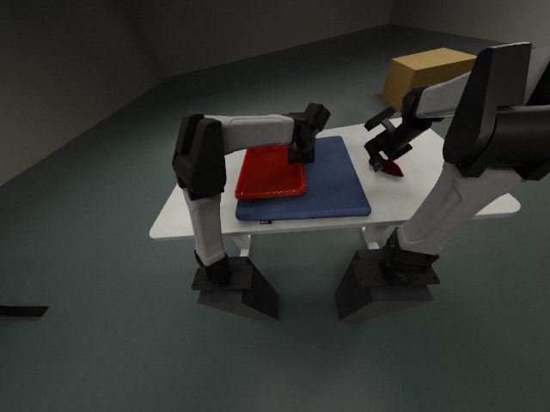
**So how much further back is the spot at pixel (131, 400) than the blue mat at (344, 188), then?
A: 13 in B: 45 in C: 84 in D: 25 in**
A

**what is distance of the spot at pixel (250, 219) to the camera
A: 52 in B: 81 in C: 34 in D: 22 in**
D

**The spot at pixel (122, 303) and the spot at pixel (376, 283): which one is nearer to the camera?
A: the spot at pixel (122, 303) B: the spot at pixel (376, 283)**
B

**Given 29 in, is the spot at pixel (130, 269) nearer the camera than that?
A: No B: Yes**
A

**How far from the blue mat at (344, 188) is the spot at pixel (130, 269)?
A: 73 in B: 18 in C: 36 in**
A

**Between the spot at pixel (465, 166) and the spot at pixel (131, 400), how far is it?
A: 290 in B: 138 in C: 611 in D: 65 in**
D

